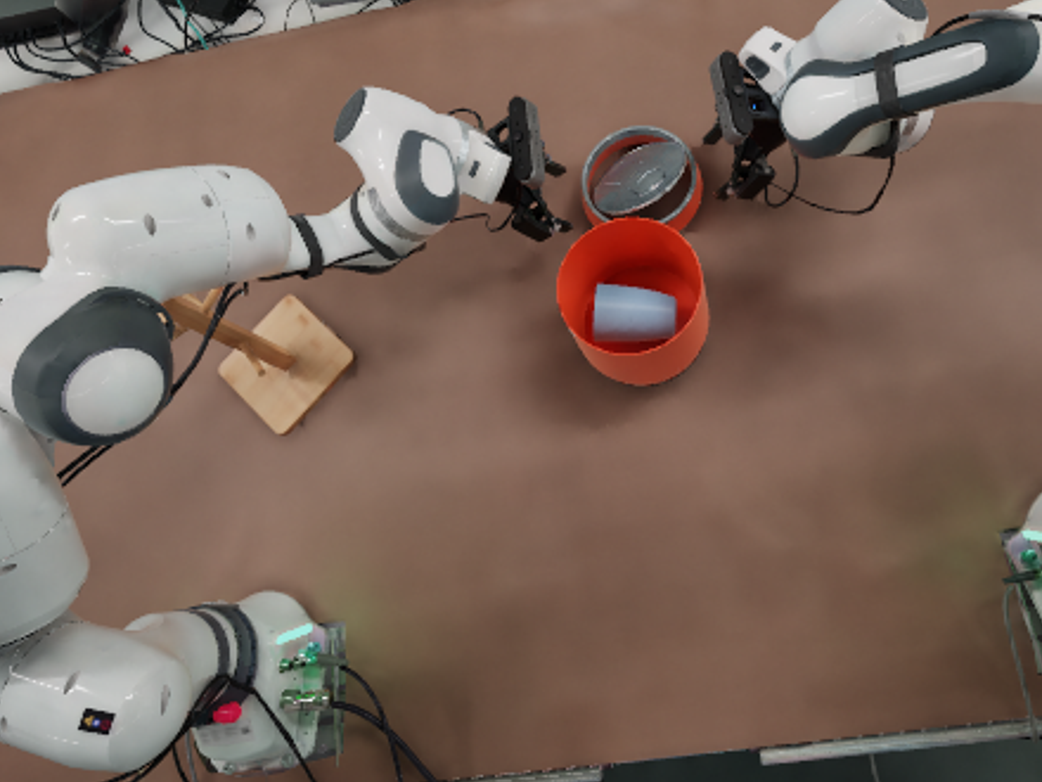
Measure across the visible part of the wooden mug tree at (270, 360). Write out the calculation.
Real size ≈ 16.2 cm
Endpoints: (238, 393), (316, 315)
Size in the image = √((316 - 238)² + (393 - 315)²) = 110 px
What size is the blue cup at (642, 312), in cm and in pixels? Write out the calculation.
Real size ≈ 10.9 cm
Endpoints: (594, 312), (677, 312)
Size in the image = 677 - 594 = 83 px
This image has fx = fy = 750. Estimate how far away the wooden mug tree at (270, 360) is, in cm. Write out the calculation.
Depth = focal length × real size / size in the image = 750 × 16.2 / 110 = 110.5 cm
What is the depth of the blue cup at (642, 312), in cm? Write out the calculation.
Depth = focal length × real size / size in the image = 750 × 10.9 / 83 = 98.5 cm
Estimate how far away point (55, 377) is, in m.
0.52
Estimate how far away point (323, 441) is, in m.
1.09
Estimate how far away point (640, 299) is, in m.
0.98
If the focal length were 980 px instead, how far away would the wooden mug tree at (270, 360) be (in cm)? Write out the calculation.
Depth = focal length × real size / size in the image = 980 × 16.2 / 110 = 144.3 cm
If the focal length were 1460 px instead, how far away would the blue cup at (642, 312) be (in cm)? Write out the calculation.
Depth = focal length × real size / size in the image = 1460 × 10.9 / 83 = 191.7 cm
